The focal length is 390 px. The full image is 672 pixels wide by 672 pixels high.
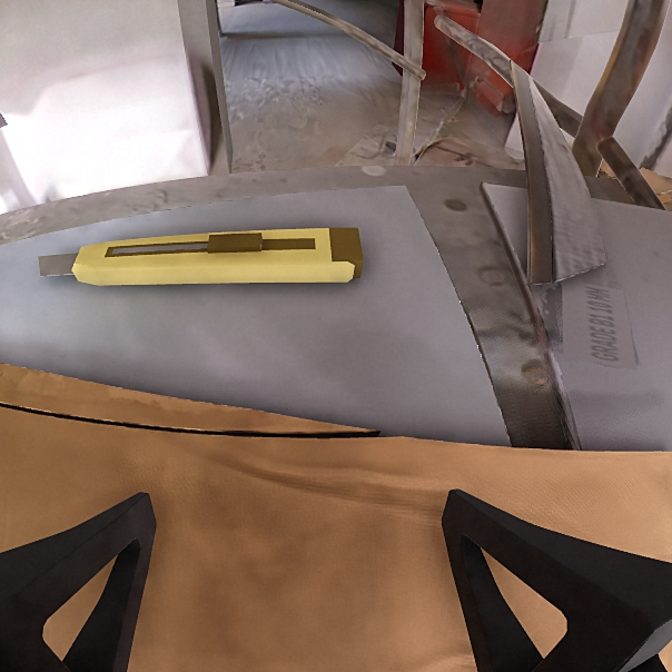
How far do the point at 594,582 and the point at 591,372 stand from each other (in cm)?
15.0

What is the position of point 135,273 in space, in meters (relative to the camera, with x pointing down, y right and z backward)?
(-0.029, -0.095, -0.166)

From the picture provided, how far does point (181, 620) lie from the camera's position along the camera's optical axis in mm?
97

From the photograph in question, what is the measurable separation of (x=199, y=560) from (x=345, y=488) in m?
0.055

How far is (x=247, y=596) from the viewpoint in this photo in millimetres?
104

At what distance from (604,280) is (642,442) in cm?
10.3

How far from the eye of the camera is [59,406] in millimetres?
127

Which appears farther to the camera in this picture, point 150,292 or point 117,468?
point 150,292

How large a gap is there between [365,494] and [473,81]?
1.659 meters

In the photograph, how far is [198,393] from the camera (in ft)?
0.494

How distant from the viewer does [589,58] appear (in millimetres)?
799

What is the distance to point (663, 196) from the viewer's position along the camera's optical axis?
23.25 inches

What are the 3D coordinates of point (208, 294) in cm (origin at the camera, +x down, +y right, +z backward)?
(-1.9, -6.0, -17.7)

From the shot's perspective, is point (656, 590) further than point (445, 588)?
No

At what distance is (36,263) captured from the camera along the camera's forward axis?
178 millimetres

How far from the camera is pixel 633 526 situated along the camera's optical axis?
121 mm
